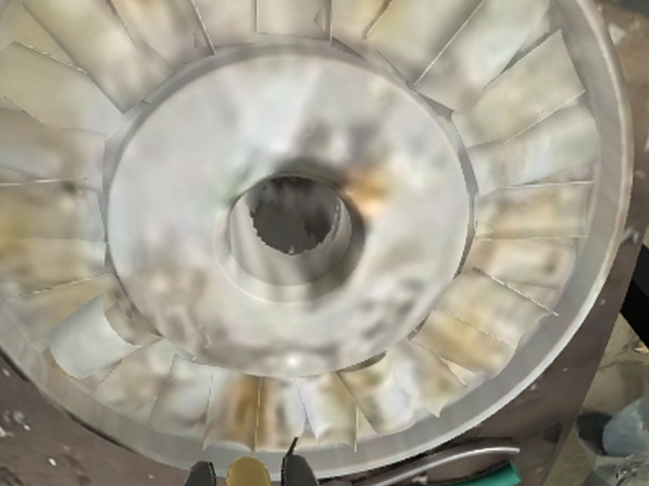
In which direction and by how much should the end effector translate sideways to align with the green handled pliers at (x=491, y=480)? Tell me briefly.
Just about 126mm right.

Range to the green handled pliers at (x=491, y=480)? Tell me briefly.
Approximately 252mm.

